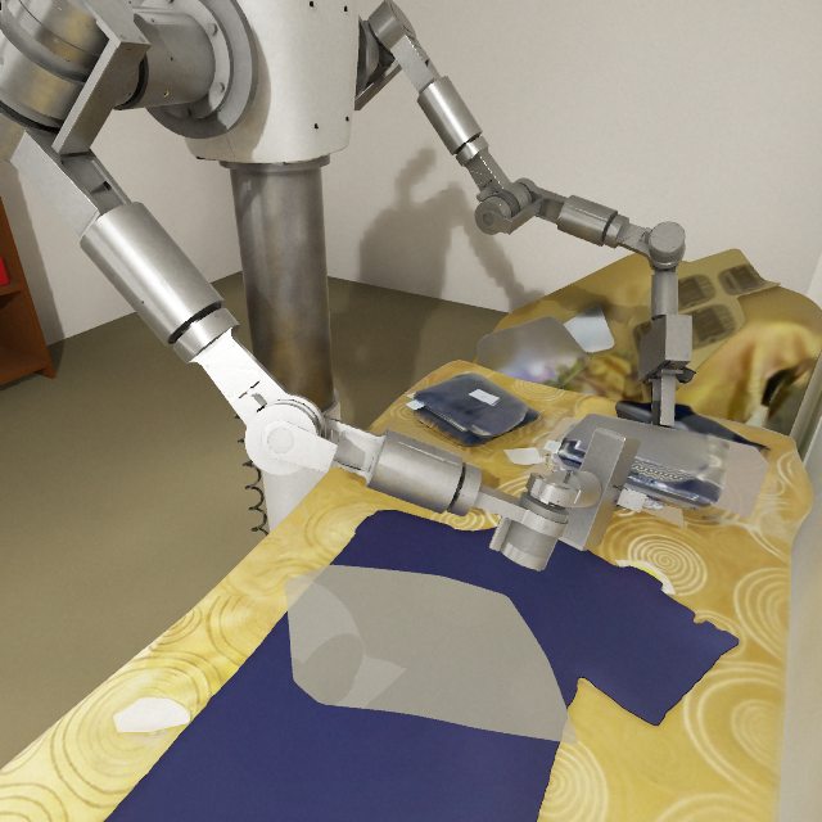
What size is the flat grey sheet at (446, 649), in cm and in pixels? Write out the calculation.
Actual size ≈ 31.9 cm
Edge pixels: (289, 625), (550, 666)
Size in the image = √((550 - 289)² + (666 - 625)²) = 264 px
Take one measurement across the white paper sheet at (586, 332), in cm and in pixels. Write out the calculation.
Actual size ≈ 13.7 cm
Edge pixels: (573, 337), (607, 324)
Size in the image = √((607 - 573)² + (337 - 324)²) = 36 px
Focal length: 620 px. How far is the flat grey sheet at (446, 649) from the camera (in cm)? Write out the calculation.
Distance from the camera = focal length × actual size / size in the image = 620 × 31.9 / 264 = 74.9 cm
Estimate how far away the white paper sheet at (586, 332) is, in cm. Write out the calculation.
Distance from the camera = focal length × actual size / size in the image = 620 × 13.7 / 36 = 235.9 cm
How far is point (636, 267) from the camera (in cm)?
266.1
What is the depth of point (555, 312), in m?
2.706
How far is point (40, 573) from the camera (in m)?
1.952
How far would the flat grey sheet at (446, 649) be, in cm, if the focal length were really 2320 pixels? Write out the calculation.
Distance from the camera = focal length × actual size / size in the image = 2320 × 31.9 / 264 = 280.3 cm
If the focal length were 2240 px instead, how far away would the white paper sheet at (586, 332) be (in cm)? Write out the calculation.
Distance from the camera = focal length × actual size / size in the image = 2240 × 13.7 / 36 = 852.4 cm
